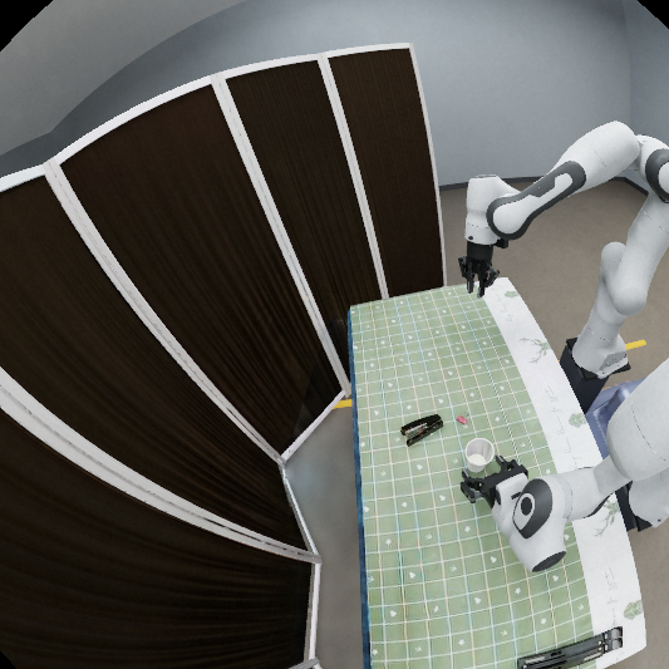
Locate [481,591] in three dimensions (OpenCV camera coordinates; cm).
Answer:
(33.1, 58.1, 48.7)

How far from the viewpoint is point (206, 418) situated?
1019 millimetres

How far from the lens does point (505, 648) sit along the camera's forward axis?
1.193 ft

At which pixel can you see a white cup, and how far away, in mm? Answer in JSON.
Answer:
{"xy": [483, 448], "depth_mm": 701}

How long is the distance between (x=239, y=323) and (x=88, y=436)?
79.6 centimetres

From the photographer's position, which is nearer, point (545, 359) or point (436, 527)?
point (436, 527)

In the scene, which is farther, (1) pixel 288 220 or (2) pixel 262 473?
(2) pixel 262 473

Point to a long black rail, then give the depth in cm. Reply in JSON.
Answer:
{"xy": [521, 659], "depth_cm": 32.0}

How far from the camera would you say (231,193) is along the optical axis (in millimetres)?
957

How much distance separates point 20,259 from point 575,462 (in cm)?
135.8

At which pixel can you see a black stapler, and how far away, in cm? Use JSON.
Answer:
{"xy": [419, 433], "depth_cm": 80.2}

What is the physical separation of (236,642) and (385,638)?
1.425 feet

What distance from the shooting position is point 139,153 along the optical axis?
0.693 meters

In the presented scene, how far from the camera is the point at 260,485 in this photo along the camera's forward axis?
115.8cm

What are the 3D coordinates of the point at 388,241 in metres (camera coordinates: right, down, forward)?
(0.304, -0.531, 1.725)

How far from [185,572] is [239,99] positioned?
135.4cm

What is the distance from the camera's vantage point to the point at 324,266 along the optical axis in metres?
1.418

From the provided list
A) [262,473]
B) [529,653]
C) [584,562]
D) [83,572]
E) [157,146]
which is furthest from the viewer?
[262,473]

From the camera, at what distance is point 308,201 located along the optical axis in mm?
1225

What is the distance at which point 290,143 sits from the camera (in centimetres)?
105.8
